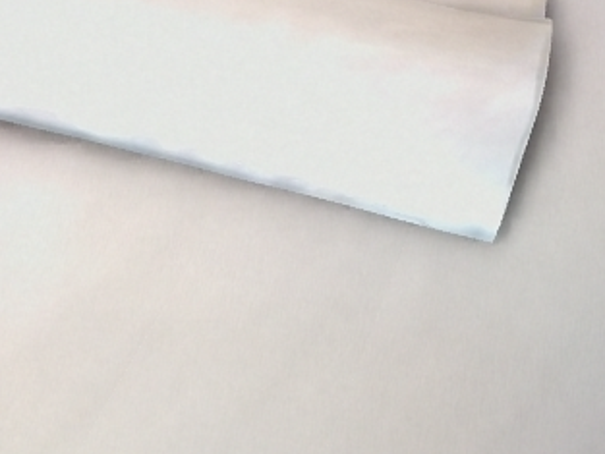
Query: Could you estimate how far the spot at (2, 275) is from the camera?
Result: 462 mm.
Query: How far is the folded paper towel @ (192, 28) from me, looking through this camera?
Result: 465 mm.
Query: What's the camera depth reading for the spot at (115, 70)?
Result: 461 mm.
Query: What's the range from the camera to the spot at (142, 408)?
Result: 453 mm.
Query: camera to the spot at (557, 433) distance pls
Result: 458 mm.
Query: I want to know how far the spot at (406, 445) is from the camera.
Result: 454 mm.
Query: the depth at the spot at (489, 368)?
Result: 462 mm.
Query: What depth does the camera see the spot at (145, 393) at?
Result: 455 mm.
